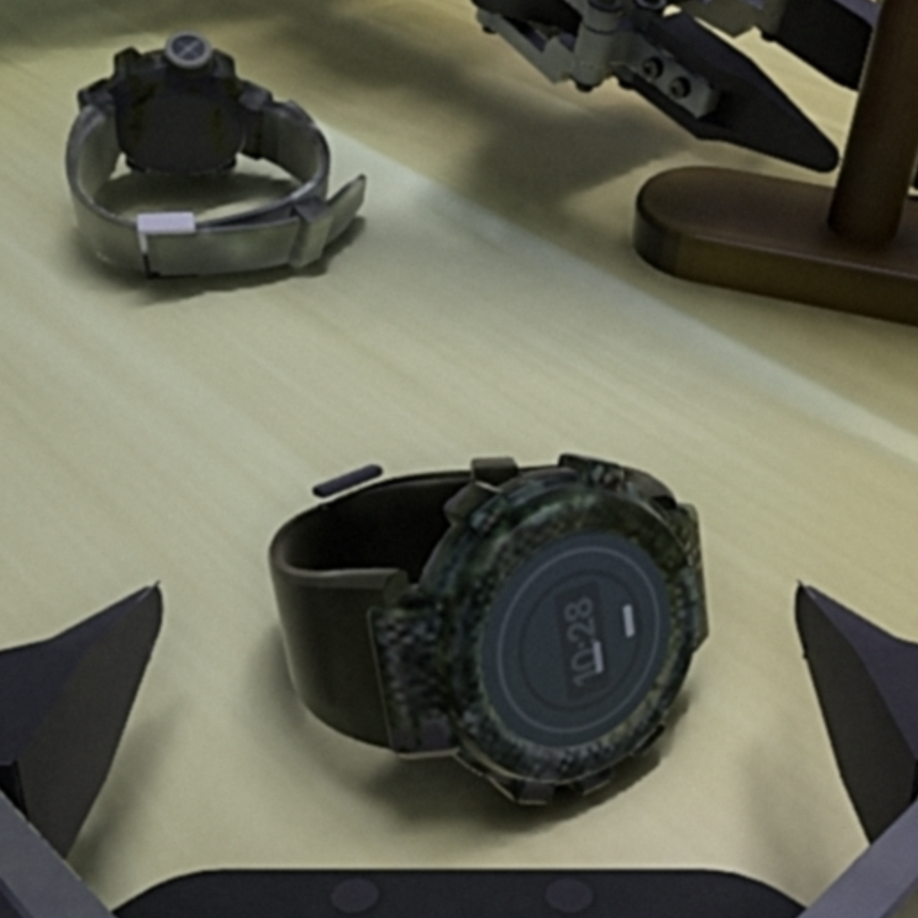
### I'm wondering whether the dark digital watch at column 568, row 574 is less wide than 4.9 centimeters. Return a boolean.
False

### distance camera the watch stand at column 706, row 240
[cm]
31.2 centimeters

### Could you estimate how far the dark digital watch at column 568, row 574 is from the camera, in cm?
17.7 centimeters

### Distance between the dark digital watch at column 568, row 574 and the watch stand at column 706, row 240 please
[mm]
162 millimeters

